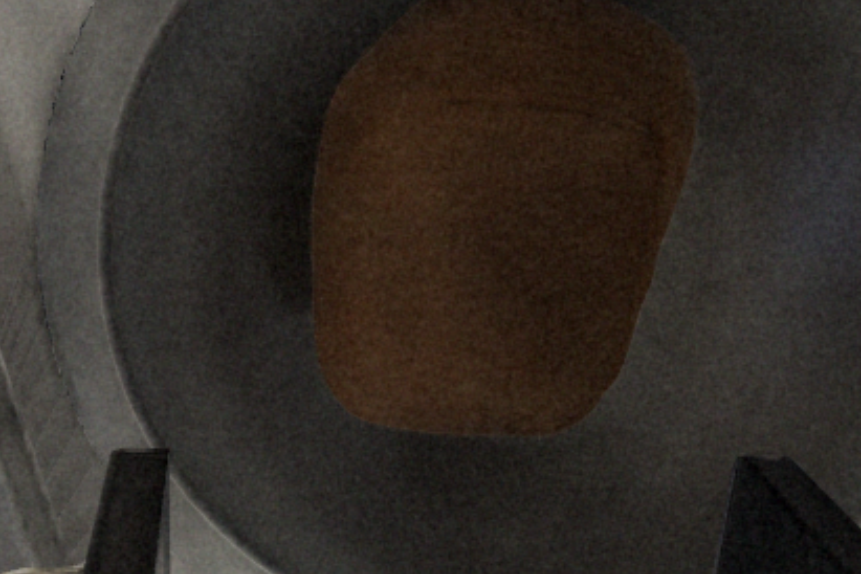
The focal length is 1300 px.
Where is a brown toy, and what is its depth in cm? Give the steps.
Position in the image: (560, 160)
Edges: (314, 166), (663, 249)
Size in pixels = √((663 − 314)² + (249 − 166)²) = 359 px
True size ≈ 5.6 cm
Depth = focal length × true size ÷ size in pixels = 1300 × 5.6 ÷ 359 = 20.3 cm
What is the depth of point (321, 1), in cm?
23.4
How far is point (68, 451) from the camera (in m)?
0.23
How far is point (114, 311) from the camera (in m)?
0.22
